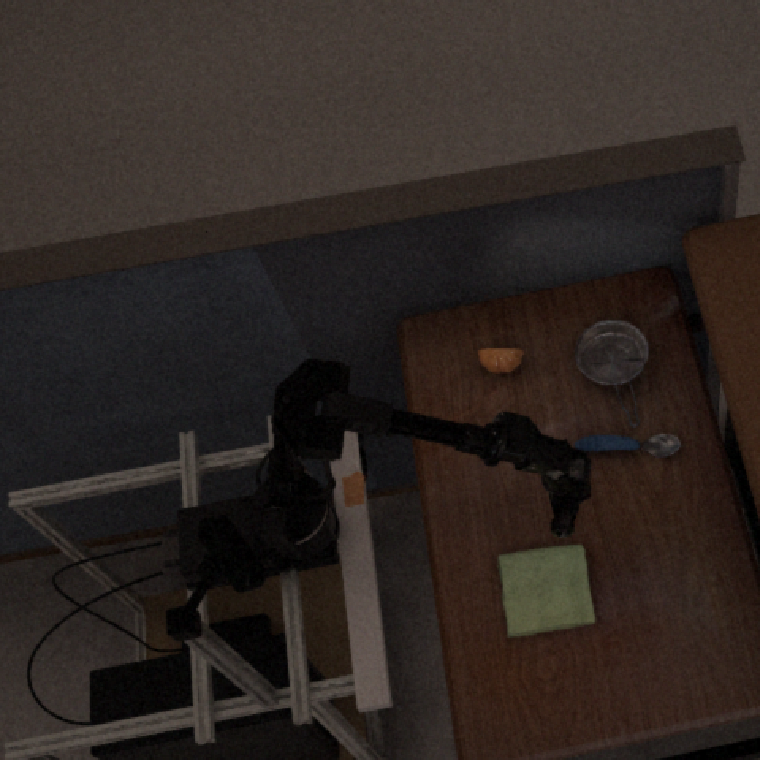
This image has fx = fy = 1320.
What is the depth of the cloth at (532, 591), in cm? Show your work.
Real span ≈ 11.0 cm
Edges: (502, 596), (588, 583)
Span in the image = sqrt((588 - 502)^2 + (596 - 583)^2) = 87 px
Distance = focal length * real span / span in the image = 1320 * 11.0 / 87 = 166.9 cm
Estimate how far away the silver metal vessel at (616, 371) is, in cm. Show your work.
Real span ≈ 8.9 cm
Edges: (600, 388), (647, 343)
Span in the image = sqrt((647 - 600)^2 + (388 - 343)^2) = 65 px
Distance = focal length * real span / span in the image = 1320 * 8.9 / 65 = 180.7 cm
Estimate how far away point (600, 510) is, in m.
1.699
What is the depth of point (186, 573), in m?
1.630
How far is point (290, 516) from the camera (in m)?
1.574
